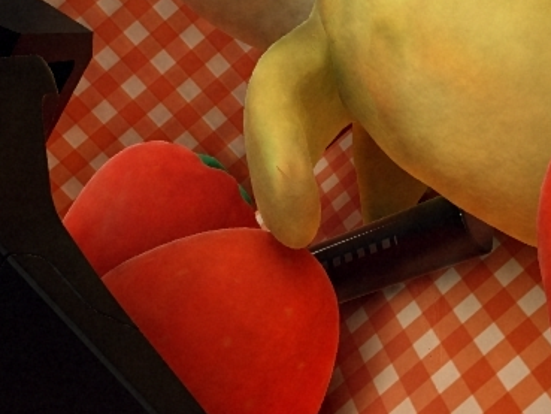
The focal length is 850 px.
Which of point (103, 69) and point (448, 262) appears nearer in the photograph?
point (448, 262)

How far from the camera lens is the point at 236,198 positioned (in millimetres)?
208

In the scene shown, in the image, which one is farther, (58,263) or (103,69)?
(103,69)

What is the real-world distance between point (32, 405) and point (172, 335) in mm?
39

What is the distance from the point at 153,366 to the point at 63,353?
11 millimetres

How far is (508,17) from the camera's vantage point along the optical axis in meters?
0.124

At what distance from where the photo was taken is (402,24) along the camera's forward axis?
131 mm

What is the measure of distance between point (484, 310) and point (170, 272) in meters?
0.058

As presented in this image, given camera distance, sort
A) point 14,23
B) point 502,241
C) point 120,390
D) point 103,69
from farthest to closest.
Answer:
point 103,69 → point 502,241 → point 14,23 → point 120,390

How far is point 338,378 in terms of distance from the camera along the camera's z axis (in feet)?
0.580

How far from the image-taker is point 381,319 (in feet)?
0.588

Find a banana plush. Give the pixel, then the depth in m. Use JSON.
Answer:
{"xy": [444, 26], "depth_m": 0.127}

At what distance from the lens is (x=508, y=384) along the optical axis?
0.143 meters

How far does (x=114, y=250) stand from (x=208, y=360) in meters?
0.058

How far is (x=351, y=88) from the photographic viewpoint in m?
0.146

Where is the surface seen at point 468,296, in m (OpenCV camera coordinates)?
(0.037, 0.017, 0.165)

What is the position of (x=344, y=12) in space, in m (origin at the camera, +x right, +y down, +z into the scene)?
(0.012, -0.033, 0.142)

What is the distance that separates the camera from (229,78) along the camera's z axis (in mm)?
238
